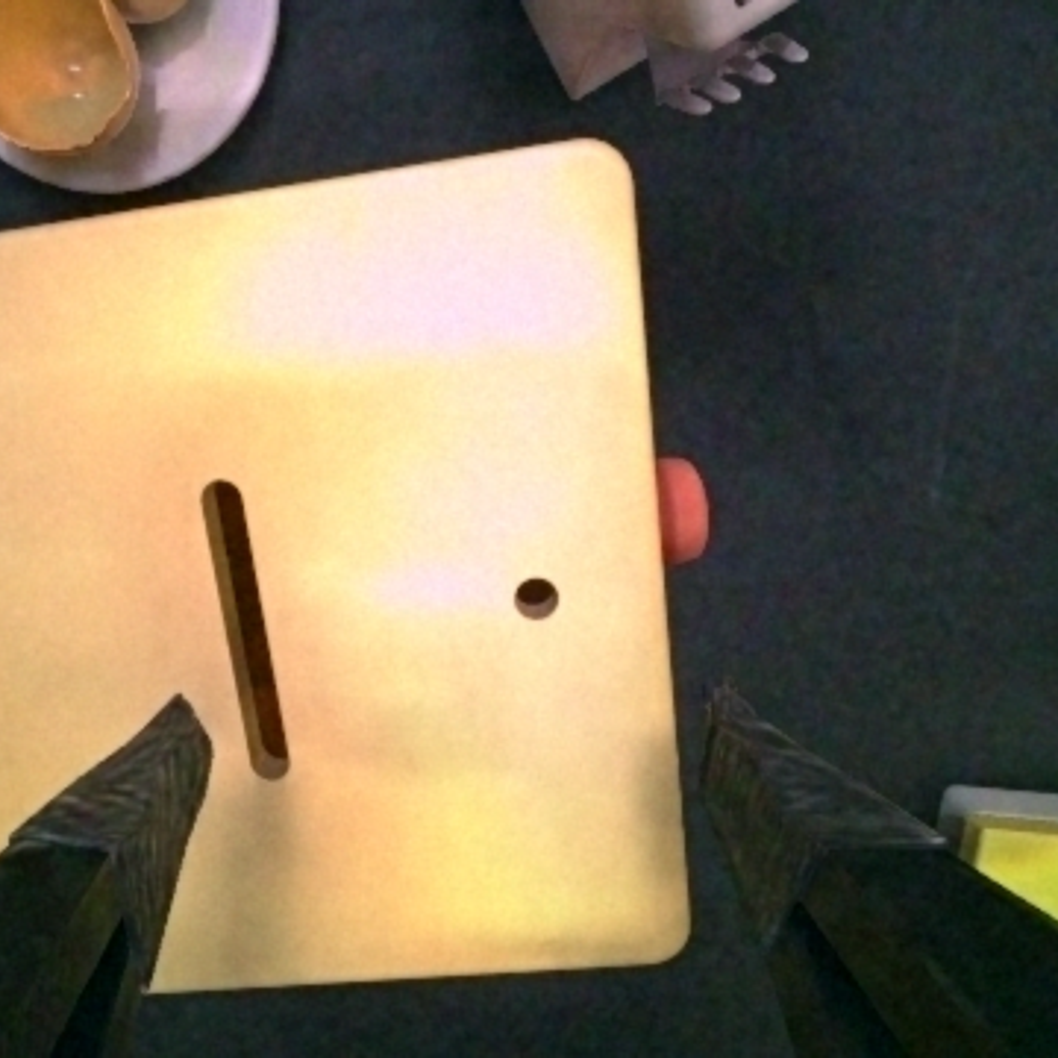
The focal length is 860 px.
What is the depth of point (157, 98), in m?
0.240
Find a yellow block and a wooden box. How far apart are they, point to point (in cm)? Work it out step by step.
Yellow block: at (1006, 803), depth ≈ 25.4 cm
Wooden box: at (454, 642), depth ≈ 15.5 cm
Difference in the image plane ≈ 17.8 cm
Depth difference = 25.4 - 15.5 = 9.9 cm
Total distance = √(difference in the image plane² + depth difference²) = √(17.8² + 9.9²) = 20.4 cm
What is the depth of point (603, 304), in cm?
14.0
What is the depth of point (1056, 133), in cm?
22.6
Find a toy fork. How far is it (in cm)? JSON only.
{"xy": [671, 66], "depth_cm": 16.1}
